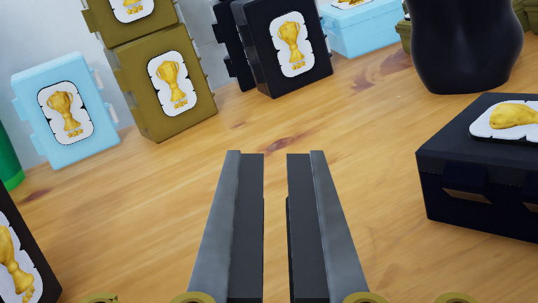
- Compute the lateral displacement of pixel <499, 21> from the center of the fingertips. Reply in plain English.
- 0.203 metres to the right, roughly.
- Pixel <531, 177> is on the left or the right of the end effector? Reply in plain English.
- Confirmed: right.
- Does pixel <533, 177> appear on the left or right relative to the tool tip? Reply in plain English.
- Right, judging by the image.
- What is the distance between the camera and pixel <531, 177>? Reply in plain English.
- Looks like 0.294 metres.
- At what distance from the camera does pixel <533, 177> appear? Reply in plain English.
- Close to 0.293 metres.
- Would a 0.2 metres advance of the TCP along its approach vector fall short of pixel <499, 21>?
- yes
